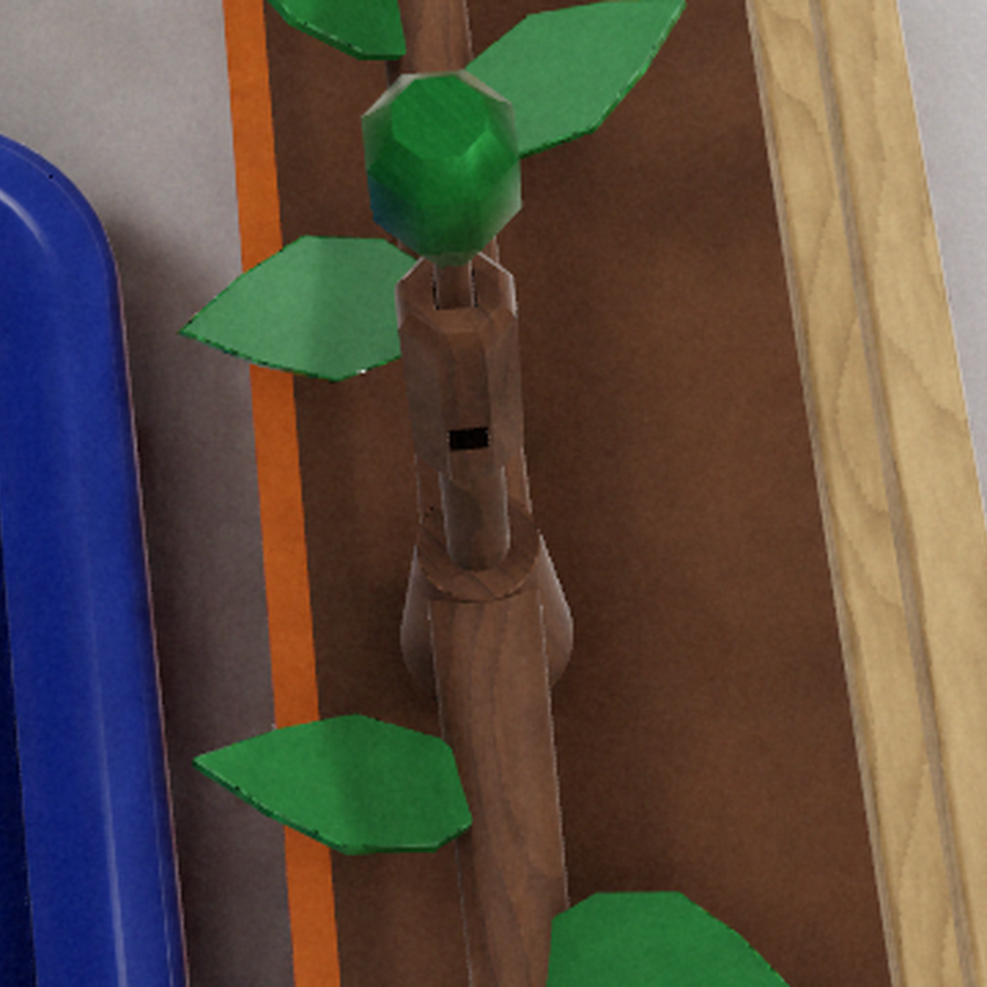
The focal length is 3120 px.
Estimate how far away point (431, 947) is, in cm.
41.7
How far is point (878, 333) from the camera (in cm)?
30.5
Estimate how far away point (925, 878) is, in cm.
32.7
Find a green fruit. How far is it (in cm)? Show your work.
Location: (451, 124)
Opposite edges: (370, 197), (520, 183)
Size in pixels = √((520 - 370)² + (197 - 183)²) = 151 px
Real size ≈ 1.5 cm
Distance from the camera = focal length · real size / size in pixels = 3120 · 1.5 / 151 = 31.0 cm
